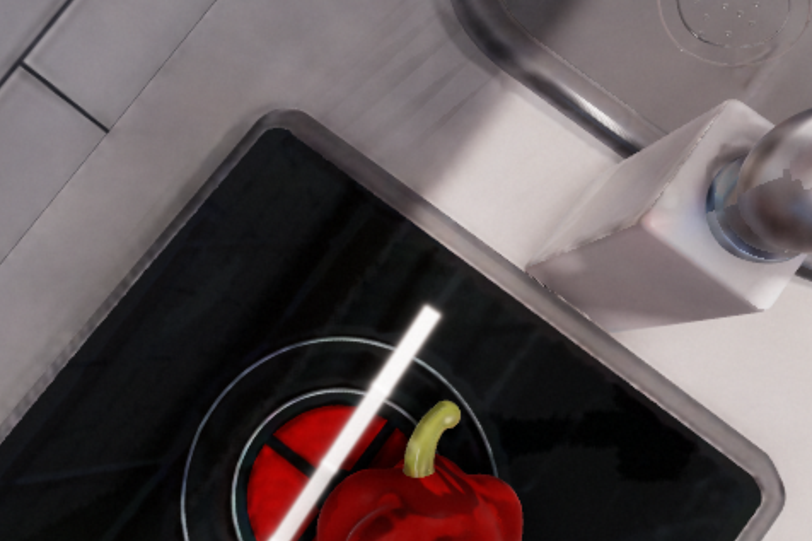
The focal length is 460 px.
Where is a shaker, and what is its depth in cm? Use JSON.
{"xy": [719, 232], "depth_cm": 8.6}
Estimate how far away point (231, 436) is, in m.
0.144
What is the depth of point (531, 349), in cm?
14.5
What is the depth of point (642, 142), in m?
0.147
